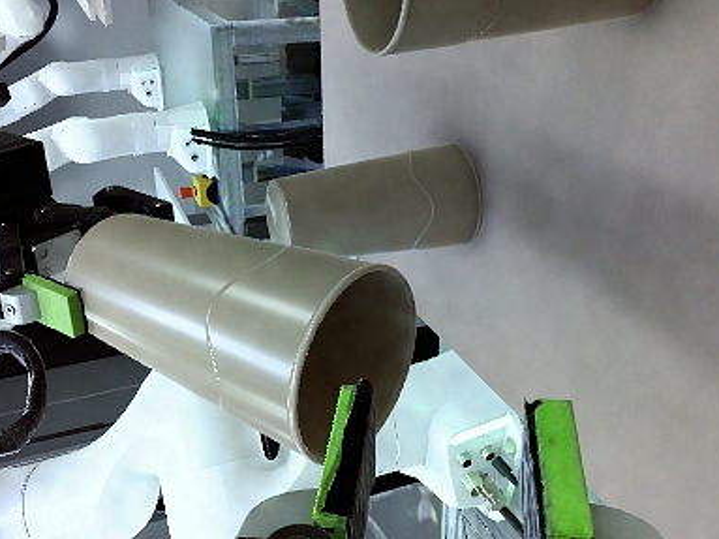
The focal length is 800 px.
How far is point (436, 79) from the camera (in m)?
0.695
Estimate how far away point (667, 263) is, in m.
0.466
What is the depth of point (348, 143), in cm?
92.0
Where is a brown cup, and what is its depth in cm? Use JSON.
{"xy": [136, 293], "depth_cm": 36.6}
